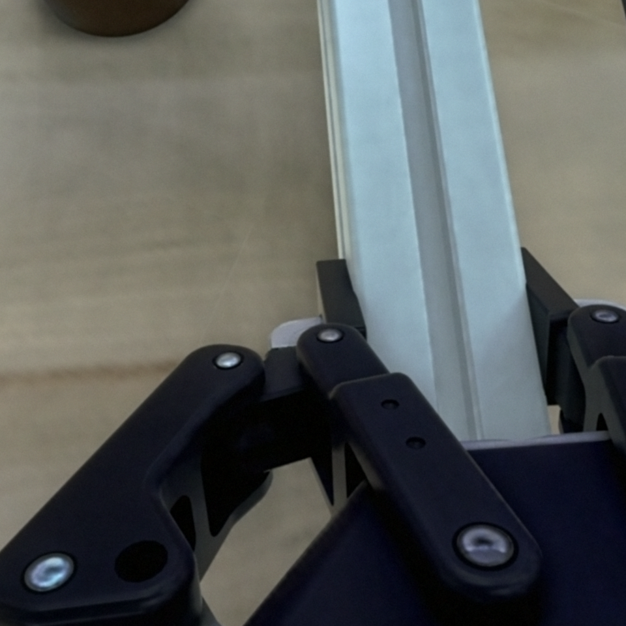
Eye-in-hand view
Check: the silver metal rail seen at (383, 97) nearer than 0.36 m to camera?
Answer: Yep
Check: the spot at (63, 430) nearer than 0.1 m to camera?
Answer: Nope
Check: the spot at (584, 554) nearer than 0.04 m to camera?
Answer: Nope
Check: the spot at (206, 293) nearer than 0.3 m to camera?
Answer: Yep
Check: the spot at (416, 476) nearer than 0.16 m to camera?
Answer: Yep
Check: the spot at (470, 47) nearer than 0.32 m to camera?
Answer: Yep
Ranking the spot at (566, 102) and the spot at (510, 549) by distance from the camera, which comes out farther?
Answer: spot at (566, 102)
How far does the silver metal rail seen at (383, 97) sit from the spot at (566, 102), in m? Roughly is fine. Number only.
Answer: 0.11
